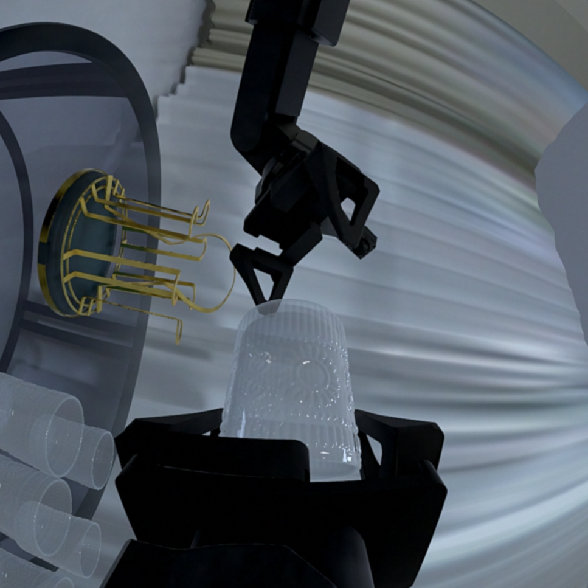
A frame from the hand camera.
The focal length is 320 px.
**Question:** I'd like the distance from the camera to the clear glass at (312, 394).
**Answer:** 14.7 cm

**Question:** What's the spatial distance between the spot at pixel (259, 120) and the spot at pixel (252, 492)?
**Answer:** 33.5 cm

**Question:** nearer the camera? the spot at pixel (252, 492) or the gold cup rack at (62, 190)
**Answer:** the spot at pixel (252, 492)

